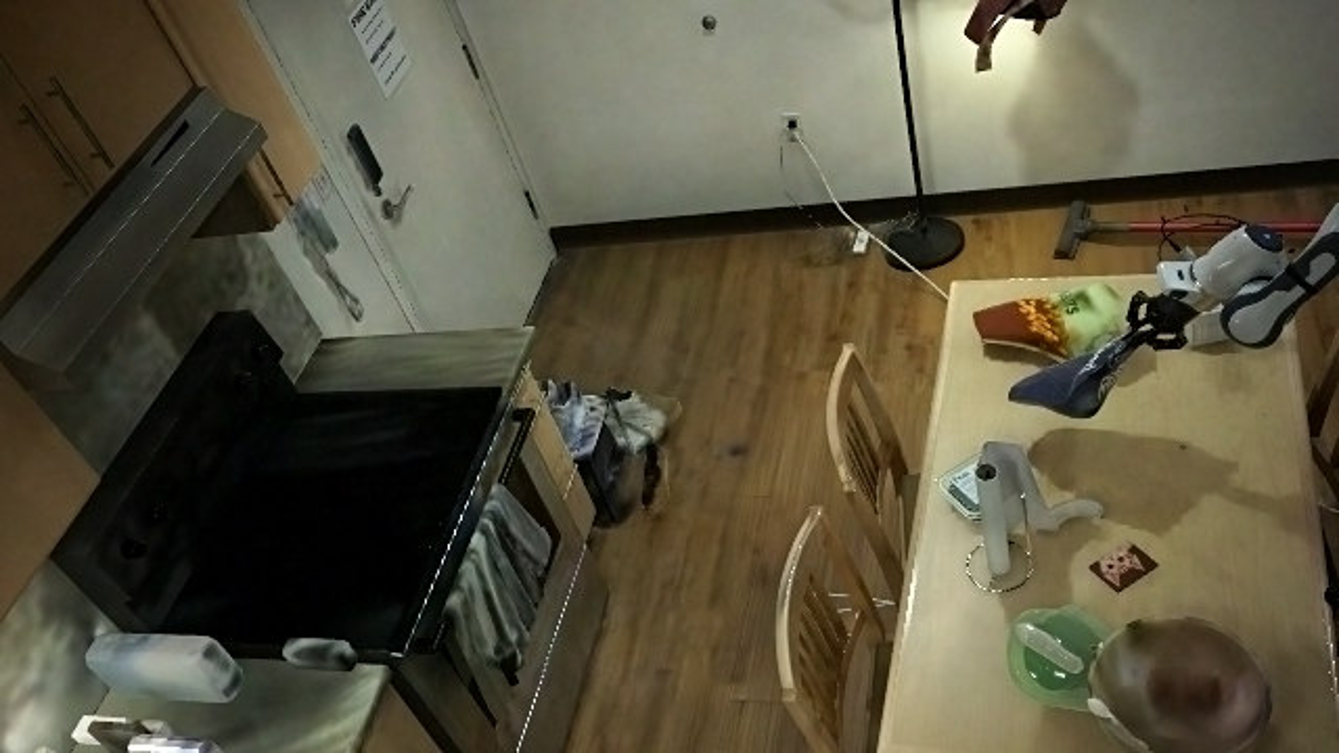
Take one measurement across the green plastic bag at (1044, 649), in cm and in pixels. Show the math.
True size ≈ 13.7 cm
Endpoints: (1008, 639), (1089, 663)
Size in the image = √((1089 − 1008)² + (663 − 639)²) = 84 px
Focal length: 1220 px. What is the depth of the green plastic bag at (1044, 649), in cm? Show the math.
Depth = focal length × true size / size in the image = 1220 × 13.7 / 84 = 199.0 cm
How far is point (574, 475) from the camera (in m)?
3.489
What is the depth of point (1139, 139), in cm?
407.2
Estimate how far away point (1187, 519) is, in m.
2.358
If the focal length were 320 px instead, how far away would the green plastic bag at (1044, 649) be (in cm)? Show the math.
Depth = focal length × true size / size in the image = 320 × 13.7 / 84 = 52.2 cm
